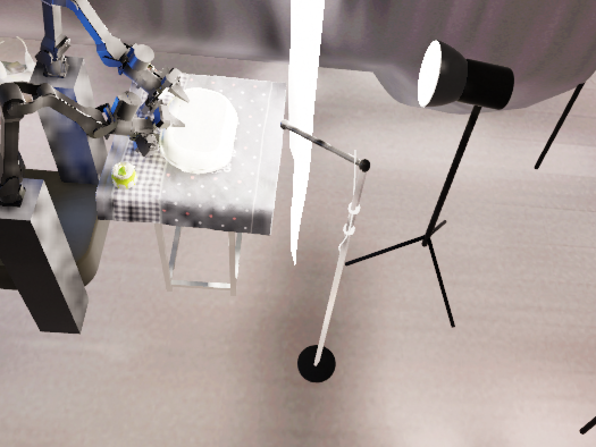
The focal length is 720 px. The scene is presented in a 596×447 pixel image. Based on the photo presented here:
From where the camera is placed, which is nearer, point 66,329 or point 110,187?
point 110,187

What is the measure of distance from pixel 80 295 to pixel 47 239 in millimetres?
463

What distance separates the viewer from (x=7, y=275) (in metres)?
2.595

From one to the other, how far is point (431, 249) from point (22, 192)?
4.668ft

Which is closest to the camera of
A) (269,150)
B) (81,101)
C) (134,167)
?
(134,167)

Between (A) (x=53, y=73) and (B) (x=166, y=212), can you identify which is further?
(A) (x=53, y=73)

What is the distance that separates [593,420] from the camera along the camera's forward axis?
2.455m

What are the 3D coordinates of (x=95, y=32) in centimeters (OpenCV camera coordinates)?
(-57.5, -54.6, 207.5)

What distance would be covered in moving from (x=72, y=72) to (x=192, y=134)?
518 mm

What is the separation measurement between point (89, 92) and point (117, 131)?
1.776 feet

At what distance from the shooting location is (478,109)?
2.064m

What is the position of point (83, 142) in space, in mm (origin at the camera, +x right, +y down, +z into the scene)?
(-741, -282, 2539)

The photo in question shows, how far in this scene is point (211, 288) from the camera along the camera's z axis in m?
2.743

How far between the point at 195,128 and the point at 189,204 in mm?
234

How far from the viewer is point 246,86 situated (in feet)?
7.718

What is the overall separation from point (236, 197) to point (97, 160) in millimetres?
802

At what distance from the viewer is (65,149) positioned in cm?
257.7

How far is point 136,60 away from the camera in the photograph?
2080 mm

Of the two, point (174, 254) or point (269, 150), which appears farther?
point (174, 254)

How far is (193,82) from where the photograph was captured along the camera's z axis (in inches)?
92.48

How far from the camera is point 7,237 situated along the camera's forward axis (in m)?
2.124

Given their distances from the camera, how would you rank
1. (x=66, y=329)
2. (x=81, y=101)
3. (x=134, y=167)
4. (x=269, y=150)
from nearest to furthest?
(x=134, y=167) → (x=269, y=150) → (x=81, y=101) → (x=66, y=329)

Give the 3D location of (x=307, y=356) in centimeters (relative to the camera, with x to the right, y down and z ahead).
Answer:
(3.4, 48.5, 264.5)
